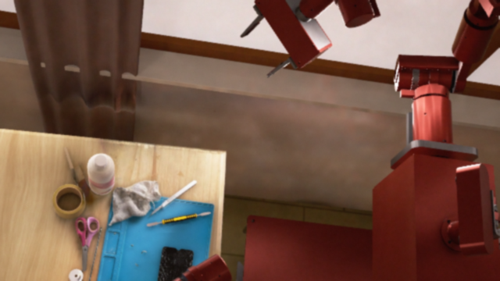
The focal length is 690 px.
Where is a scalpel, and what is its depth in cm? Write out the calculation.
Position in the image: (189, 186)
Edges: (150, 215), (195, 181)
Size in pixels = √((195 − 150)² + (215 − 181)²) = 56 px
Real size ≈ 13.9 cm
Depth = focal length × real size ÷ size in pixels = 690 × 13.9 ÷ 56 = 171.3 cm
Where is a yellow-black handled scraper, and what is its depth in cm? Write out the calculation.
Position in the image: (188, 217)
Edges: (146, 225), (210, 212)
Size in pixels = √((210 − 146)² + (225 − 212)²) = 65 px
Real size ≈ 15.2 cm
Depth = focal length × real size ÷ size in pixels = 690 × 15.2 ÷ 65 = 161.4 cm
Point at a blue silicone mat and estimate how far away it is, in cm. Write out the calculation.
Position in the image: (178, 232)
Edges: (104, 235), (209, 247)
Size in pixels = √((209 − 104)² + (247 − 235)²) = 106 px
Real size ≈ 24.1 cm
Depth = focal length × real size ÷ size in pixels = 690 × 24.1 ÷ 106 = 156.9 cm
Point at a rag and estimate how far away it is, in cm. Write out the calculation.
Position in the image: (123, 199)
Edges: (112, 206), (160, 194)
Size in pixels = √((160 − 112)² + (206 − 194)²) = 49 px
Real size ≈ 11.5 cm
Depth = focal length × real size ÷ size in pixels = 690 × 11.5 ÷ 49 = 161.9 cm
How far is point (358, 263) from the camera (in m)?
2.263
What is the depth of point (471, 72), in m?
1.711
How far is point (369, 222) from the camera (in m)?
2.604
